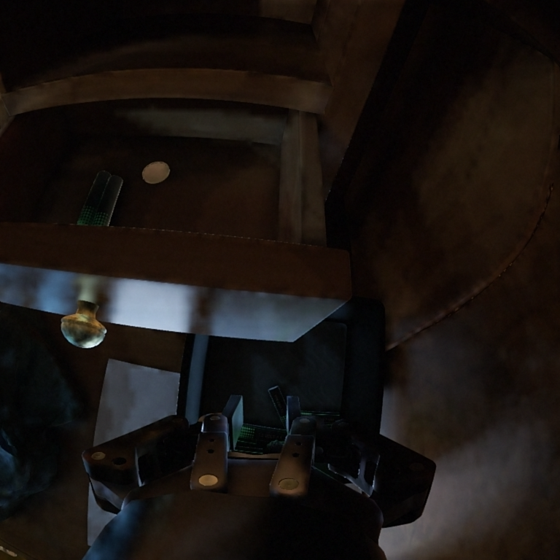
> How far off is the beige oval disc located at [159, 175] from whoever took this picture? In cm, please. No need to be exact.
17cm
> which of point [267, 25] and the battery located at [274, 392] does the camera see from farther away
The battery located at [274, 392]
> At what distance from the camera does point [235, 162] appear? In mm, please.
183mm
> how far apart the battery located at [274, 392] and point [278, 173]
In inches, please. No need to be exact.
7in
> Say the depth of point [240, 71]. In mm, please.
102mm
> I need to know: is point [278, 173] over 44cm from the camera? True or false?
False
